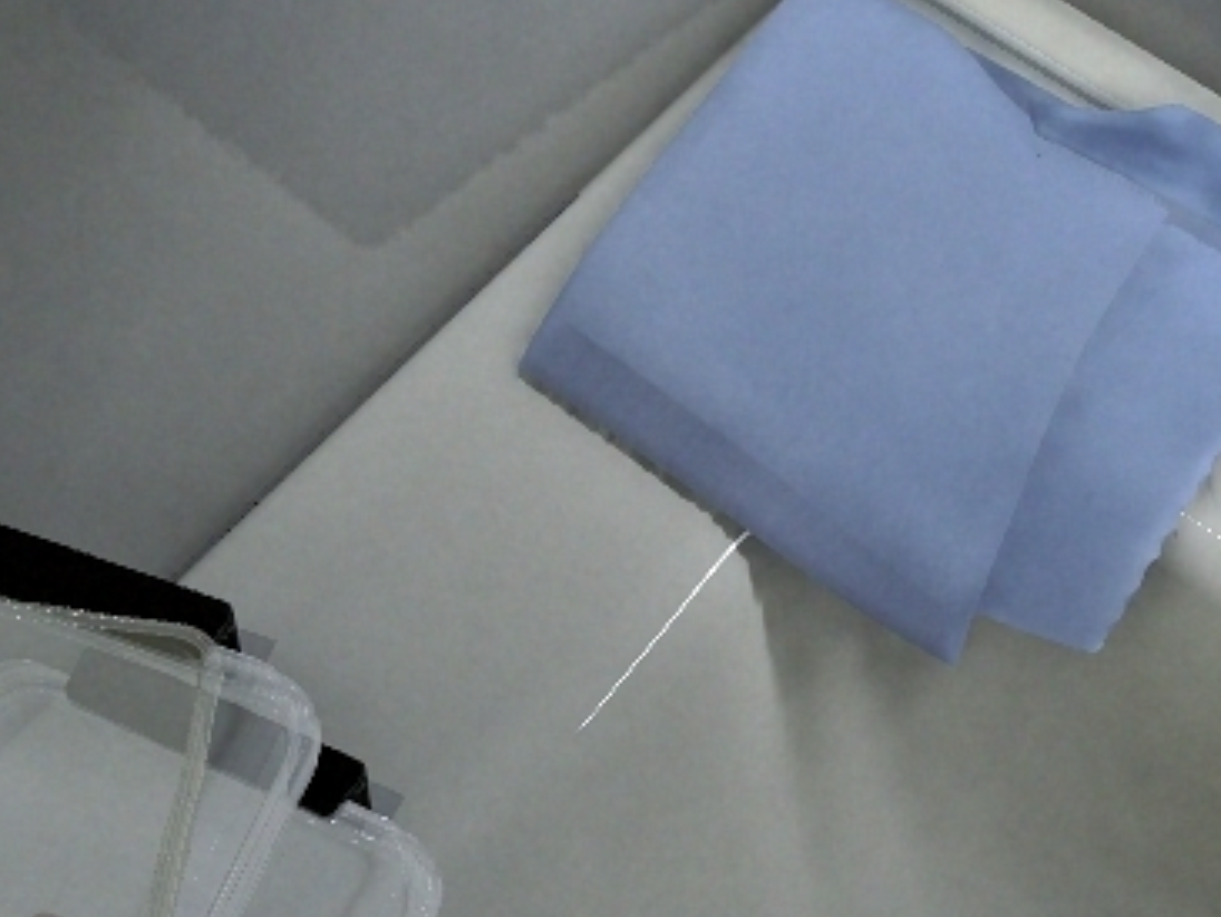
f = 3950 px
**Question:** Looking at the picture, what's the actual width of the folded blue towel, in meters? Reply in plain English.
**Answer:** About 0.170 meters, judging by the image.

